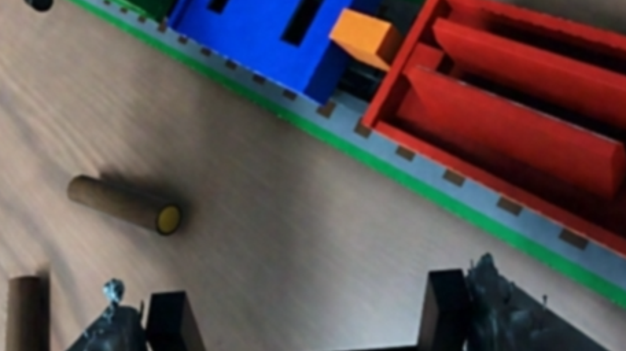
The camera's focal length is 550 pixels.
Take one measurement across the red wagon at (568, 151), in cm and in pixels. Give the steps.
Physical size ≈ 5.7 cm
Edge pixels: (550, 220), (601, 30)
Apparent size = √((601 − 550)² + (220 − 30)²) = 197 px
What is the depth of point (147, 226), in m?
0.29
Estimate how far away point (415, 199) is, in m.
0.23
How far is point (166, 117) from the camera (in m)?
0.33
